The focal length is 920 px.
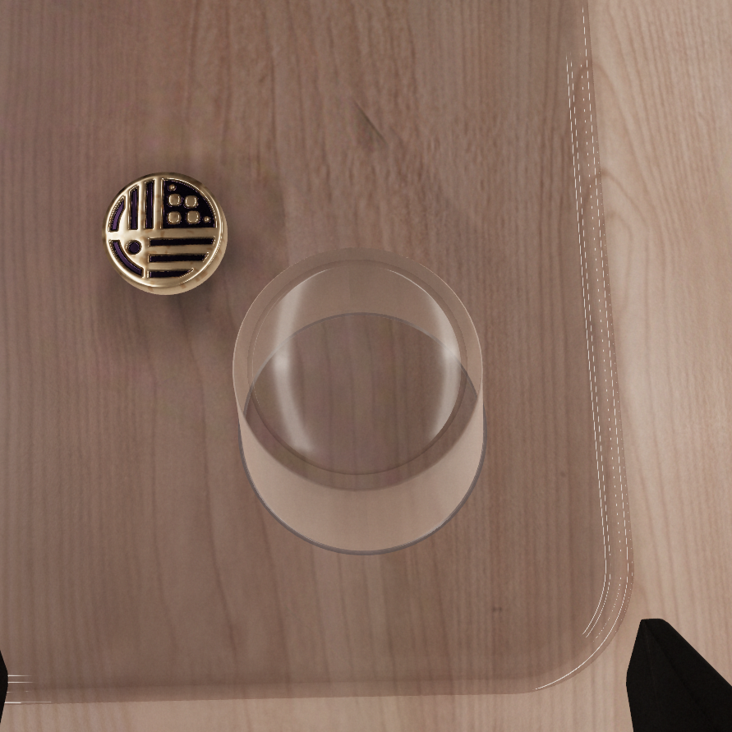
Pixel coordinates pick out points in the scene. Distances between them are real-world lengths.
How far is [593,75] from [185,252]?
140 millimetres

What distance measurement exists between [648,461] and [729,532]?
30 millimetres

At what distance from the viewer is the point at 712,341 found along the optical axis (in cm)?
27.0

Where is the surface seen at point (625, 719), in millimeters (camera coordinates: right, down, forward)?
(71, 96, 250)

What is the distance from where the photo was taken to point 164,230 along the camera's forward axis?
24.6 centimetres

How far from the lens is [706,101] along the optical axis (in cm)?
28.5

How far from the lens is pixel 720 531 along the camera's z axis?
25.9cm

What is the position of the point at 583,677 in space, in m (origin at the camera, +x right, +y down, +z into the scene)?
(0.060, 0.086, 0.252)

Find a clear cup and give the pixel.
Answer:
[322,448]

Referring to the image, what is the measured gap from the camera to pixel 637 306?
272 millimetres

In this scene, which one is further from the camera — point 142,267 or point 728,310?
point 728,310

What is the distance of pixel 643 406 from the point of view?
26.6cm

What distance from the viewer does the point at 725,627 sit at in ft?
0.834

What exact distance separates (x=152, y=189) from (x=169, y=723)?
0.146 m

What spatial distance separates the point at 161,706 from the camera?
251 millimetres

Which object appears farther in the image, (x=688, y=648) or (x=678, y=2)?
(x=678, y=2)

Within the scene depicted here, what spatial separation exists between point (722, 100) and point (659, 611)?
156 millimetres

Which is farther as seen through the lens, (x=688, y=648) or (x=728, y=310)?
(x=728, y=310)
